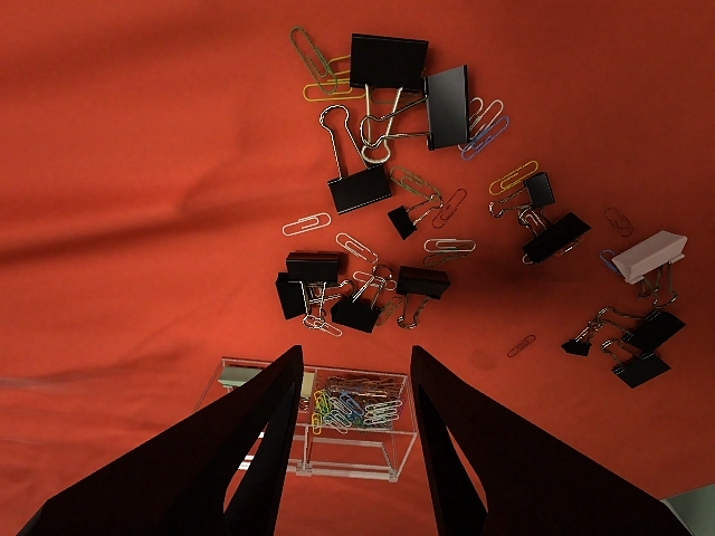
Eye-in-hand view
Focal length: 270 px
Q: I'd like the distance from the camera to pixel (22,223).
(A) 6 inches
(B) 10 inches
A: (A) 6 inches
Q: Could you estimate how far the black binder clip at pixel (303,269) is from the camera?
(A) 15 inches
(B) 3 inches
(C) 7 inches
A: (C) 7 inches
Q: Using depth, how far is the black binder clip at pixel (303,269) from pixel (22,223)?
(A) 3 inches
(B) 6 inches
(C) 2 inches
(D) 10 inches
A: (B) 6 inches
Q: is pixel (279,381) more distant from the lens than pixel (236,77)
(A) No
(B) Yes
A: (A) No
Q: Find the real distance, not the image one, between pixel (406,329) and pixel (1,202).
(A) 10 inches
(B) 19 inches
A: (A) 10 inches
